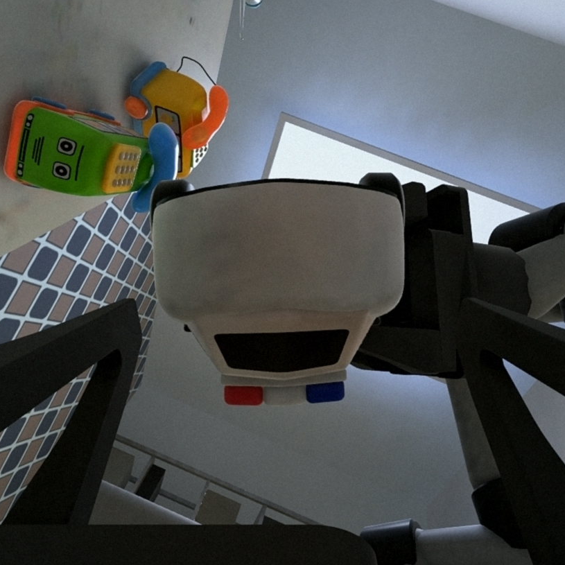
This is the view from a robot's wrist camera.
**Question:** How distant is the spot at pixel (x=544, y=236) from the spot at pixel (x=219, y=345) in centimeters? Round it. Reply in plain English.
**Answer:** It's about 23 centimetres.

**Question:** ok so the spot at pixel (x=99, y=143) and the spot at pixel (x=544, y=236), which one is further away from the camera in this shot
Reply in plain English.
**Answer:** The spot at pixel (x=99, y=143) is the more distant one.

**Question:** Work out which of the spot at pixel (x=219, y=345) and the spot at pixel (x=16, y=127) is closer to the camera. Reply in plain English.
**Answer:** Should be the spot at pixel (x=219, y=345).

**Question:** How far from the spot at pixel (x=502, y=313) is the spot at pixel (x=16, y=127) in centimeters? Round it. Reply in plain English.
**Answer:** Looks like 33 centimetres.

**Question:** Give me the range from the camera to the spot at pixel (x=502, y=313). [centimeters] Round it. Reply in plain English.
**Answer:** 9 centimetres, roughly.

